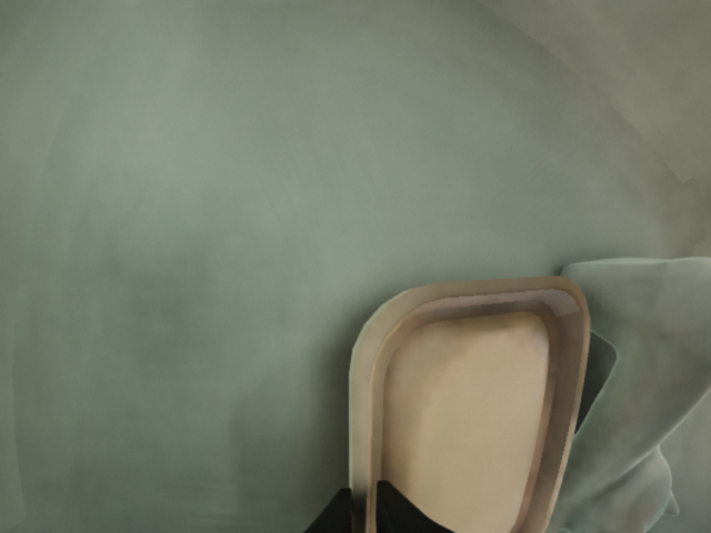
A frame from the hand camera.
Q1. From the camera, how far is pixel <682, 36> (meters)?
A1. It's 0.089 meters away.

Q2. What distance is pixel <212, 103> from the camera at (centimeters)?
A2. The camera is 9.3 centimeters from pixel <212, 103>.

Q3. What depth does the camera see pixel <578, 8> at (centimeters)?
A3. It's roughly 10.3 centimeters from the lens.

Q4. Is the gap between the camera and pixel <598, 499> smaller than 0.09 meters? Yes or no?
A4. no

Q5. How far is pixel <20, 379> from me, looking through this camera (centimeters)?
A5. Around 6.8 centimeters.

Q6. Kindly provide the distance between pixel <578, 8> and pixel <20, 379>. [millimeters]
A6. ~229 millimeters

